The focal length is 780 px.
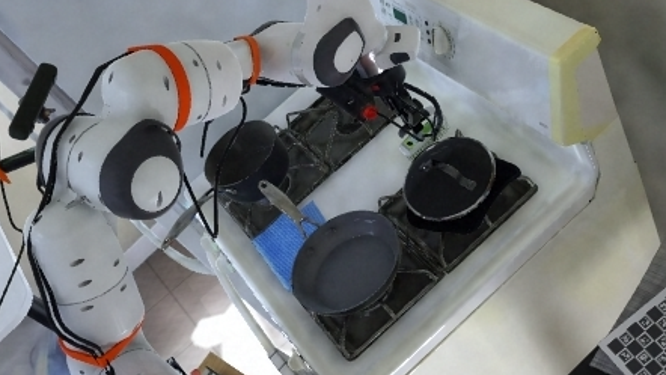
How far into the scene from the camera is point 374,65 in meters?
1.289

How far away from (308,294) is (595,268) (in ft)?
1.728

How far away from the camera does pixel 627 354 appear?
3.893 feet

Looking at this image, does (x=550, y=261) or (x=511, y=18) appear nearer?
(x=511, y=18)

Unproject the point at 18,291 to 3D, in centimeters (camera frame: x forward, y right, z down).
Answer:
(215.7, -84.6, 28.2)

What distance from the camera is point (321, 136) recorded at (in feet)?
5.676

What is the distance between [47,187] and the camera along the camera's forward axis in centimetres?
96.3

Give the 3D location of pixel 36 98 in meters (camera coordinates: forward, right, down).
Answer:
(1.399, -0.513, -0.154)

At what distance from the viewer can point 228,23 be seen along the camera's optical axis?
66.99 inches

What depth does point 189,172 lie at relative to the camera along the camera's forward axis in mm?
1825

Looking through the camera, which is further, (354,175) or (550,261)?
(354,175)

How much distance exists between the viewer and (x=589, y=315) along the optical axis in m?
1.470

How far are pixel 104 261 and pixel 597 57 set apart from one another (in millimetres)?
740

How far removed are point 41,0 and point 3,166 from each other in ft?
1.064

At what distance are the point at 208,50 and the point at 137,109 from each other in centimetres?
13.1

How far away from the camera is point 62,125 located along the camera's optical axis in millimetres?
981

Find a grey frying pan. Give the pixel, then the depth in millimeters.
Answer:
(359, 271), 1357 millimeters

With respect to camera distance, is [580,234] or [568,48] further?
[580,234]
